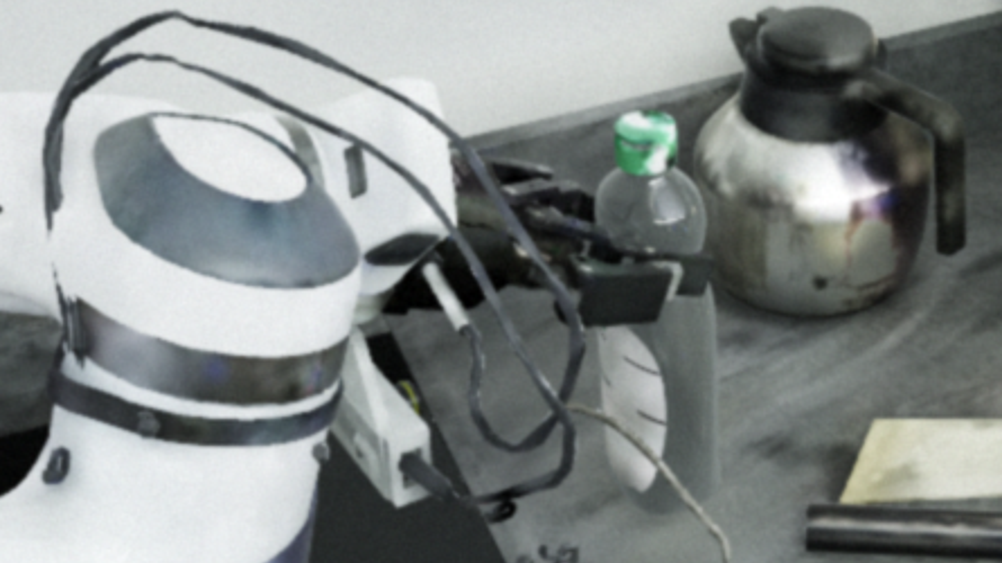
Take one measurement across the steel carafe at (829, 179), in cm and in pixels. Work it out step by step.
Actual size ≈ 21.2 cm
Edges: (829, 7), (829, 317)
Size in pixels = 317 − 7 = 310 px
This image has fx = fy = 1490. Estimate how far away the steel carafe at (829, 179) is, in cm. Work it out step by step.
Depth = focal length × actual size ÷ size in pixels = 1490 × 21.2 ÷ 310 = 101.9 cm
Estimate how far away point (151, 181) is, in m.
0.494
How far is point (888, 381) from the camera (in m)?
1.014
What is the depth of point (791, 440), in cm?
97.0
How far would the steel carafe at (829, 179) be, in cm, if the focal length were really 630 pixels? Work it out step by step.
Depth = focal length × actual size ÷ size in pixels = 630 × 21.2 ÷ 310 = 43.1 cm
